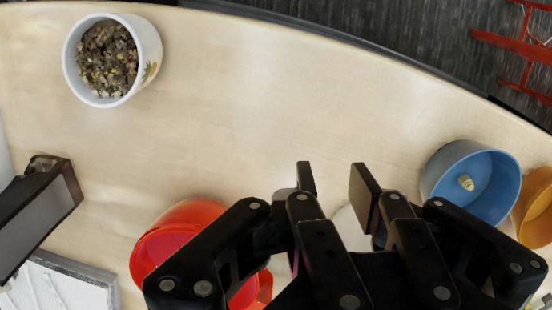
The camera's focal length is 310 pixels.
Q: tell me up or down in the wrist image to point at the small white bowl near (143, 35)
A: Up
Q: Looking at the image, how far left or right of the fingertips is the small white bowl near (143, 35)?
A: Left 132 mm
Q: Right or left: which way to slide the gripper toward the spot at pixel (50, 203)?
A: Left
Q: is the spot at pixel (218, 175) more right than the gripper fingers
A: No
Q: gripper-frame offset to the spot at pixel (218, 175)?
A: Left 88 mm, then down 70 mm, then forward 146 mm
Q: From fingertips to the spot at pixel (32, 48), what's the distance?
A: 340 mm
